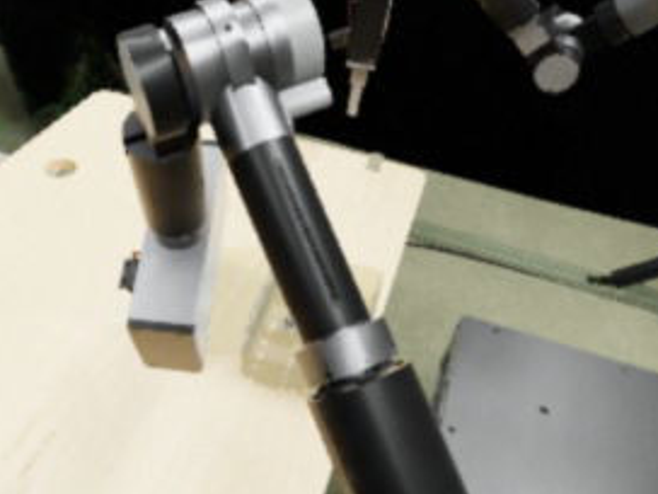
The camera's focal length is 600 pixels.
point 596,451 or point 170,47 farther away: point 596,451
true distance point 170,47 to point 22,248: 55.6 cm
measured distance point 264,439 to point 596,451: 56.4 cm
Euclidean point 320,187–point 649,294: 128.5 cm
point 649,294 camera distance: 180.9 cm
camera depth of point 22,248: 71.3 cm
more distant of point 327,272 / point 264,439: point 264,439
